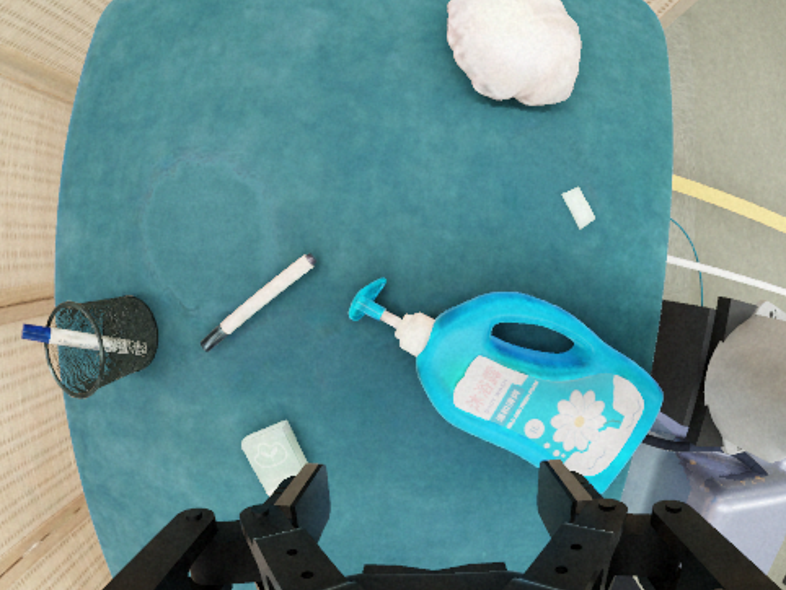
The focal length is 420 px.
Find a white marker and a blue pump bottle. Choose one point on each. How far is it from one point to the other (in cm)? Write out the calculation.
White marker: pixel (261, 297), depth: about 35.7 cm
Blue pump bottle: pixel (542, 405), depth: about 34.4 cm
Difference across the image: about 26.9 cm
Depth difference = 35.7 - 34.4 = 1.3 cm
Total distance = sqrt(difference across the image^2 + depth difference^2) = sqrt(26.9^2 + 1.3^2) = 26.9 cm
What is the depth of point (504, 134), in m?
0.352
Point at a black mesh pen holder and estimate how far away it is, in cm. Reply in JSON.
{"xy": [121, 318], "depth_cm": 31.2}
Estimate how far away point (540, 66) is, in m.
0.289
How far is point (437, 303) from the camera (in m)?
0.382
